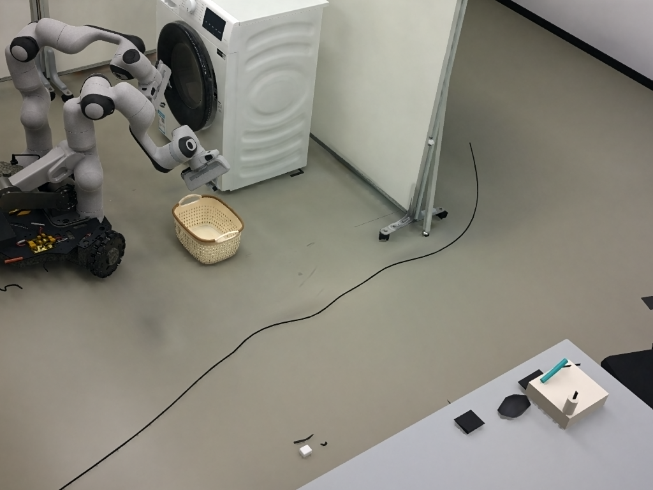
### Does the camera see point <611, 322> from a shorter distance than point <65, 448>?
No

### Compute the norm of the vector from the beige basket seen at <206, 251> to point <417, 60>. In m, please. Roughly is fine.
1.2

### Based on this photo, what's the distance between point <403, 381> and point <611, 322> in m? Roughly is fine.
1.0

### Please compute the straight-line distance between point <500, 364> and point <32, 263>. In m, please. Roughly is fine.
1.9

### What's the distance from my viewpoint to the beige basket seen at <206, 251> in m? Roughly is fine.
3.6

